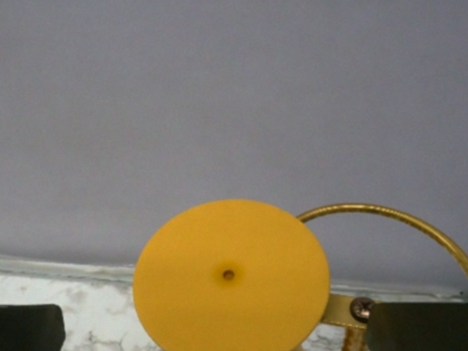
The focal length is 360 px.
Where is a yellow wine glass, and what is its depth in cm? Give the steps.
Position in the image: (269, 265)
Edges: (133, 296), (329, 296)
Apparent span = 329 − 133 = 196 px
True span ≈ 7.2 cm
Depth = focal length × true span ÷ apparent span = 360 × 7.2 ÷ 196 = 13.2 cm
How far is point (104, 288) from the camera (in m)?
0.578
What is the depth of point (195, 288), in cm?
14.1
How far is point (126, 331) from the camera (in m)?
0.515
